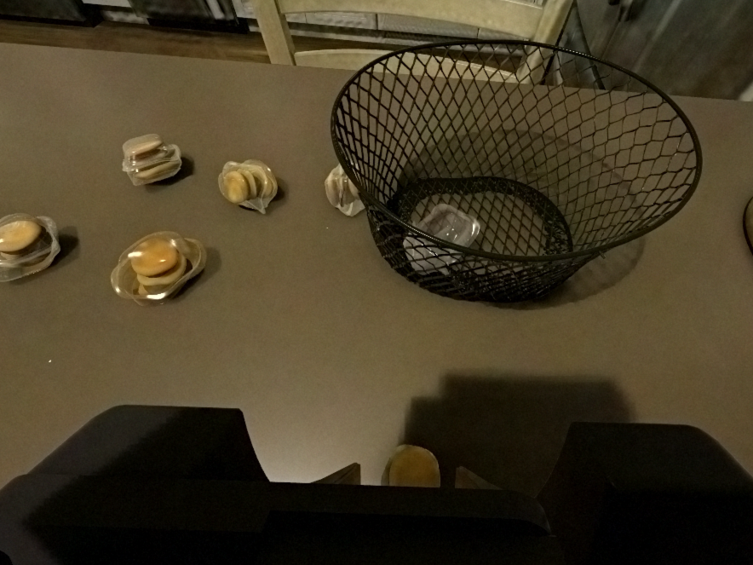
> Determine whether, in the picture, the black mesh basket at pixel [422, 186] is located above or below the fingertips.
above
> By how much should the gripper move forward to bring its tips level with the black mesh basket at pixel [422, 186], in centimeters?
around 19.0 cm
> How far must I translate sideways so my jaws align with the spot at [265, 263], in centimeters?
left 10.7 cm
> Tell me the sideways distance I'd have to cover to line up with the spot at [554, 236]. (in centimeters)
right 10.9 cm
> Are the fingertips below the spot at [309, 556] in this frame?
no
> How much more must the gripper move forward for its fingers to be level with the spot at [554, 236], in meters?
around 0.156 m
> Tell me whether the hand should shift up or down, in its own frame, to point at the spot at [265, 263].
up
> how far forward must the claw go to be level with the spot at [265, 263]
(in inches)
around 4.9 in
